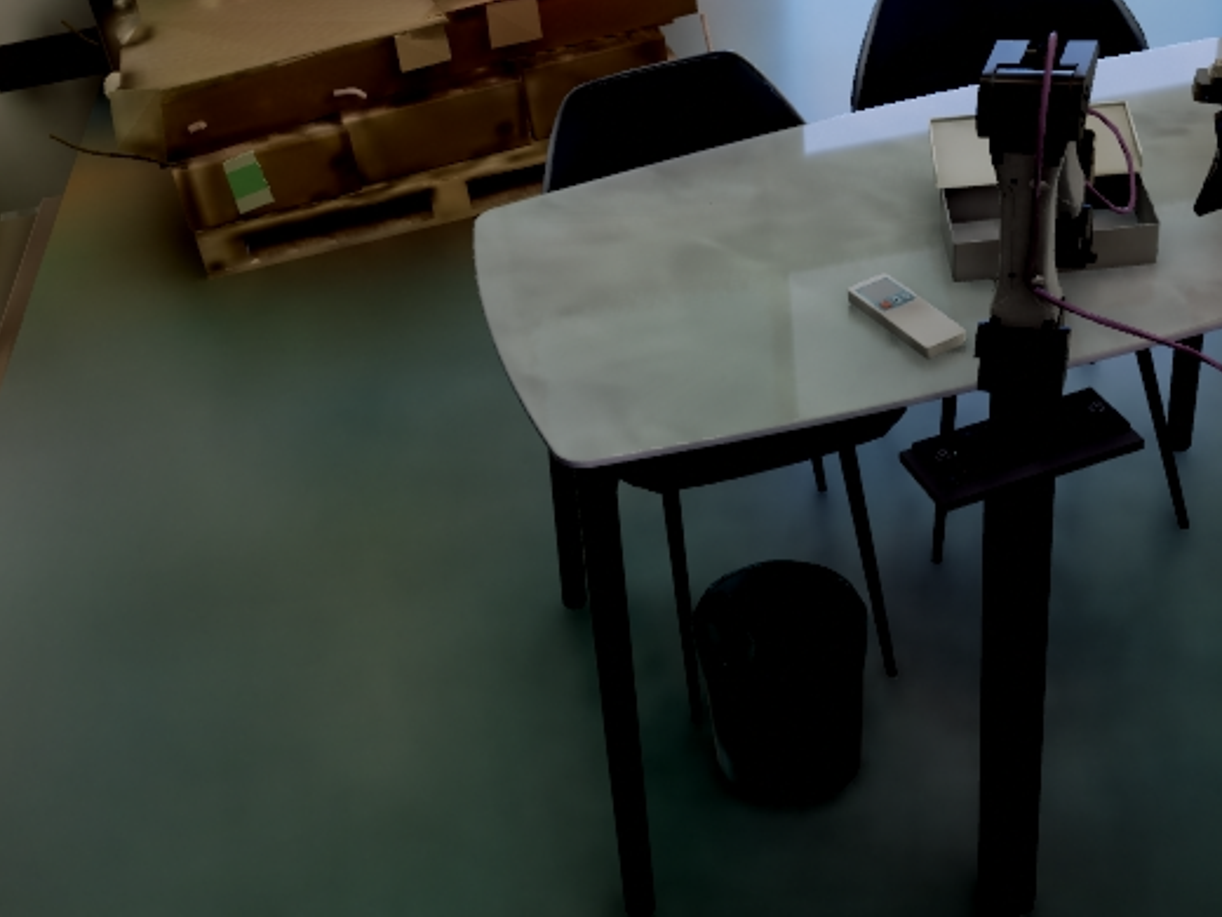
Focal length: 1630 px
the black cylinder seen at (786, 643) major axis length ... 0.3 m
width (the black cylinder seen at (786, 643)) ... 0.2 m
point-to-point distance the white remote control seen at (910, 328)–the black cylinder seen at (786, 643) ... 0.7 m
